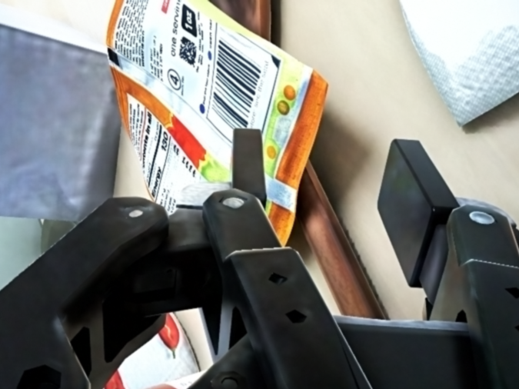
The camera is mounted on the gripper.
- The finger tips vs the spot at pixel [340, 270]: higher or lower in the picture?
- In the picture, the finger tips appear higher than the spot at pixel [340, 270].
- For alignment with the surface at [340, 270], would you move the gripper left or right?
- Looks like right.
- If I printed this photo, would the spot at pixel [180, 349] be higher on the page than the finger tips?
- No.
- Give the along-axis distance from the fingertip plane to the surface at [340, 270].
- Estimated 4.8 centimeters.
